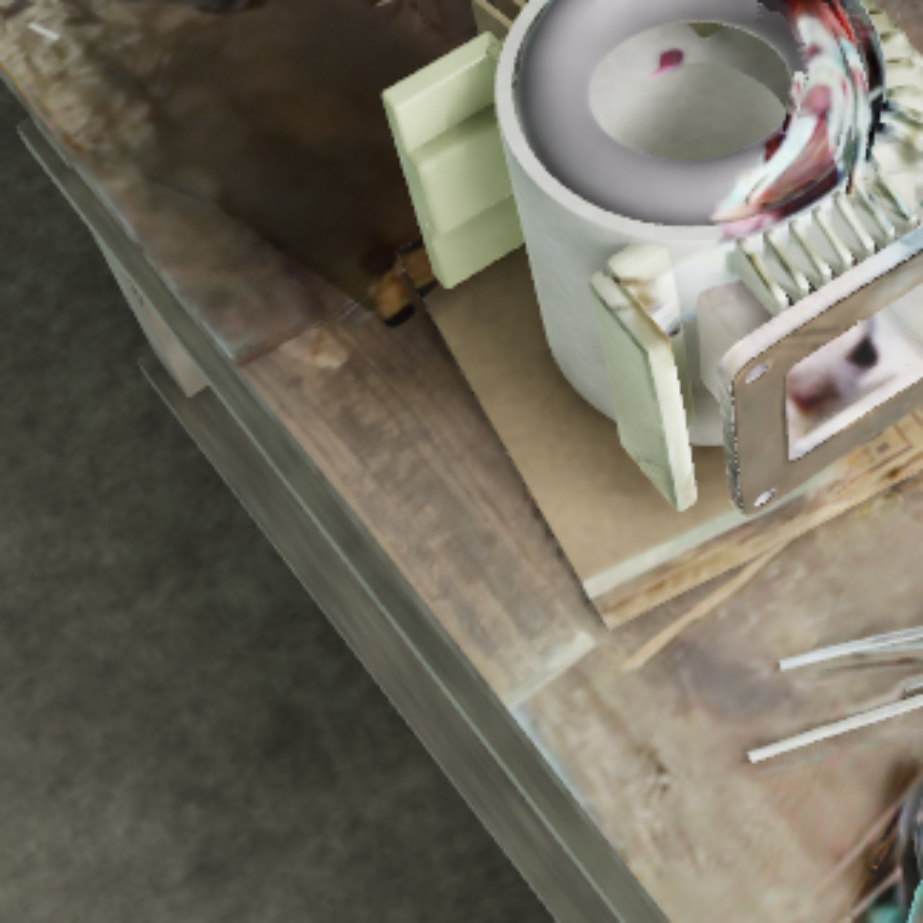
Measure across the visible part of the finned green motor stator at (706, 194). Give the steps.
Physical span ≈ 22.7 cm
Edge pixels: (540, 304), (919, 54)
Span in pixels = √((919 − 540)² + (304 − 54)²) = 454 px
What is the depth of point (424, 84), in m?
1.052
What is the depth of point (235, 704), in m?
2.135
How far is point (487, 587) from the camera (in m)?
1.130
